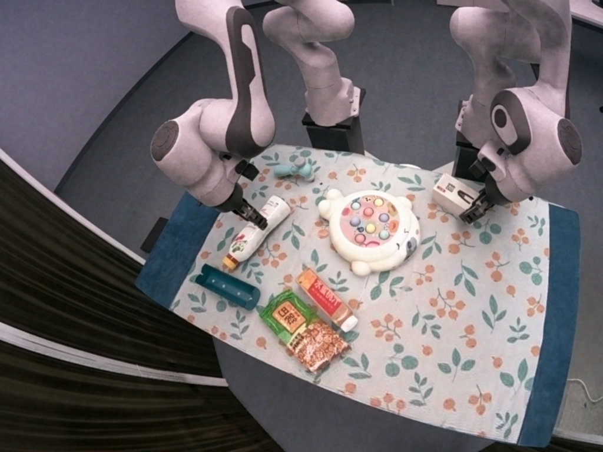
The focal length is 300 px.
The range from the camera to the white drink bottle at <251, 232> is 29 inches.
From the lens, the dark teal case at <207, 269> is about 30 inches away.
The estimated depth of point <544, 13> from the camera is 9 inches.
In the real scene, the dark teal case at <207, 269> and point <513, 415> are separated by 32 inches, point to point.
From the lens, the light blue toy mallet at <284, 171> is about 33 inches away.
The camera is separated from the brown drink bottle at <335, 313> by 23 inches.
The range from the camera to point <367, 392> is 21 inches.
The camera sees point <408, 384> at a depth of 20 inches.
